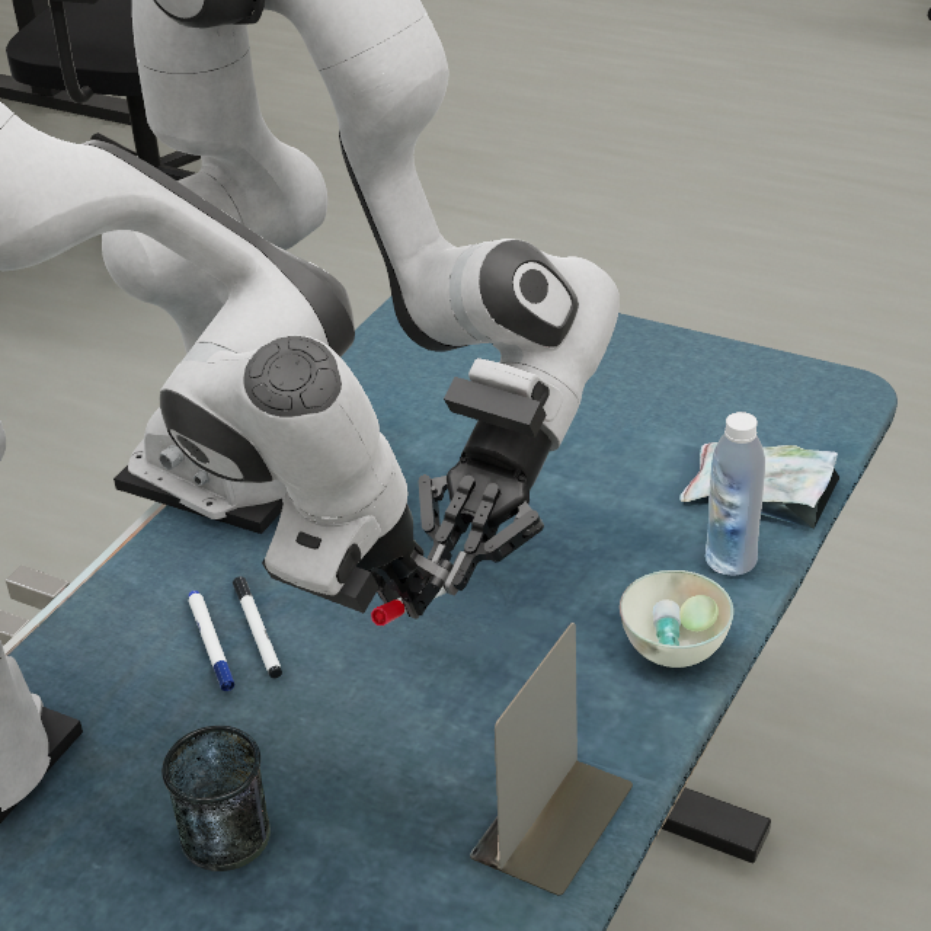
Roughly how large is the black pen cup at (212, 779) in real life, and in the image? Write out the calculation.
Real size: about 13.0 cm
Edge pixels: (206, 727), (225, 871)
Size in the image = sqrt((225 - 206)^2 + (871 - 727)^2) = 145 px
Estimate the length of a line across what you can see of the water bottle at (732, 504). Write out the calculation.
Real size: about 5.5 cm
Edge pixels: (708, 503), (762, 506)
Size in the image = sqrt((762 - 708)^2 + (506 - 503)^2) = 54 px
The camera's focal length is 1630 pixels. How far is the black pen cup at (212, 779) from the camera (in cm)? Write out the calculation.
Distance = focal length * real size / size in the image = 1630 * 13.0 / 145 = 146.1 cm
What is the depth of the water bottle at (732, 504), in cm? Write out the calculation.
Distance = focal length * real size / size in the image = 1630 * 5.5 / 54 = 166.0 cm
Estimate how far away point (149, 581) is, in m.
1.784
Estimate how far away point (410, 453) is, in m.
1.947
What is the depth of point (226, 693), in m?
1.644
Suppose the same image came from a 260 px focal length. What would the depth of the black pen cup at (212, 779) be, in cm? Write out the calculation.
Distance = focal length * real size / size in the image = 260 * 13.0 / 145 = 23.3 cm
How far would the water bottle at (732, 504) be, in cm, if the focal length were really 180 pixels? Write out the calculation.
Distance = focal length * real size / size in the image = 180 * 5.5 / 54 = 18.3 cm
